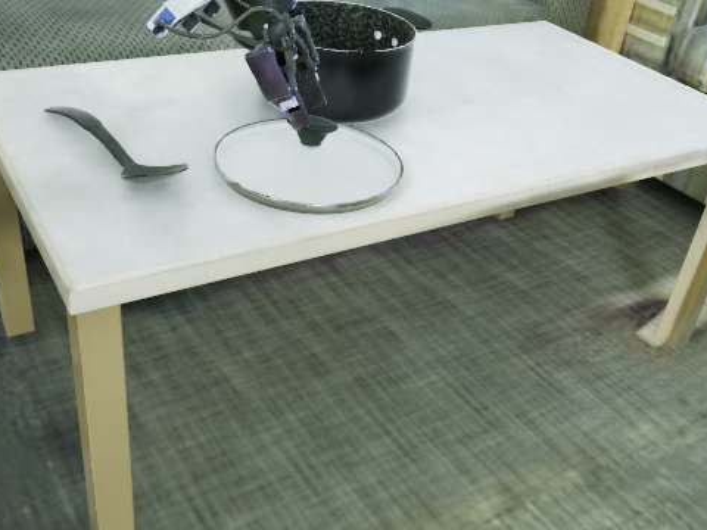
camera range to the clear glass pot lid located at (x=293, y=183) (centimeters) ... 91.2
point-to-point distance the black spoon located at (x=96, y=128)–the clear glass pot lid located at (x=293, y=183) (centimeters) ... 26.0
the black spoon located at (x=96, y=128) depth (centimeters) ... 97.1
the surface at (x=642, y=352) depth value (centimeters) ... 149.5
